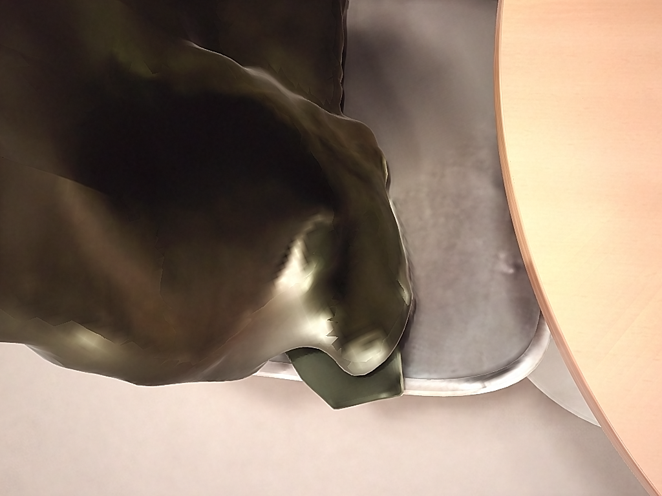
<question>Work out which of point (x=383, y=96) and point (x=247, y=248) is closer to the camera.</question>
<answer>point (x=247, y=248)</answer>
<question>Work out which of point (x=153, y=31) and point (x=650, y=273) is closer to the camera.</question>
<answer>point (x=650, y=273)</answer>
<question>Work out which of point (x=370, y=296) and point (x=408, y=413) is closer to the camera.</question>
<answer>point (x=370, y=296)</answer>
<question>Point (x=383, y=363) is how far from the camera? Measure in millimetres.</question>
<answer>approx. 640 mm</answer>
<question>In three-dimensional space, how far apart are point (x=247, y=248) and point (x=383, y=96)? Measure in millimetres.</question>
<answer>approx. 262 mm</answer>
